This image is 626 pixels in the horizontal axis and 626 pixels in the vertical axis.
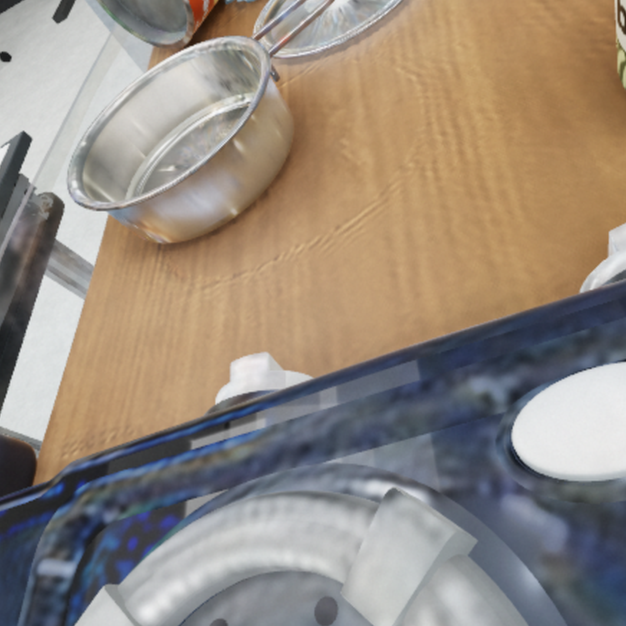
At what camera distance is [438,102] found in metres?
0.200

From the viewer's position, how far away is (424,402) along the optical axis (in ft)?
0.297

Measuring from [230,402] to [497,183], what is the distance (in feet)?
0.354

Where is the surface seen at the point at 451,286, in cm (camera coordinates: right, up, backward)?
(4.2, 0.8, -15.2)

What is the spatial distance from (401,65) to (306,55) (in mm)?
57

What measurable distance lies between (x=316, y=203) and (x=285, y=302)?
4.4cm

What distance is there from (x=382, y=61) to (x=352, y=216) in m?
0.090

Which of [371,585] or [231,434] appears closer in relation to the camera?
[371,585]

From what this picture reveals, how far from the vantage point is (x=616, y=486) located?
0.226 ft

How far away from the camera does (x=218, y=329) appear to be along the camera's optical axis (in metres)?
0.193

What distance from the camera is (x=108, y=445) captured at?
0.189m

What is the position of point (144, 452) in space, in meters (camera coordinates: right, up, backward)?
(-0.034, -0.029, -0.117)

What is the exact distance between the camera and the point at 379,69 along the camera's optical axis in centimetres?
23.1

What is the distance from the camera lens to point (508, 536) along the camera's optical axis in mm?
74

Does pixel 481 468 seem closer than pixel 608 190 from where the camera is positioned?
Yes

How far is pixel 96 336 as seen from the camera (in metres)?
0.226

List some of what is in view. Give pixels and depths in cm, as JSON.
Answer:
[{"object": "white stove button", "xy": [583, 445], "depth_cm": 7.1}, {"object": "silver metal pan", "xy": [206, 131], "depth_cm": 27.2}]

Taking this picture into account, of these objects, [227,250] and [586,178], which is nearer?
[586,178]
